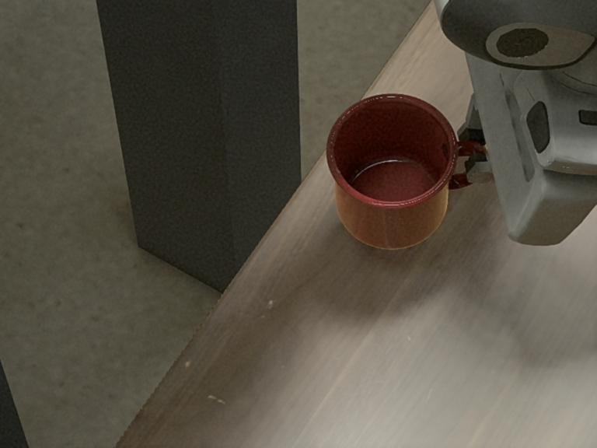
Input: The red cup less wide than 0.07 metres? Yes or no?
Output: no
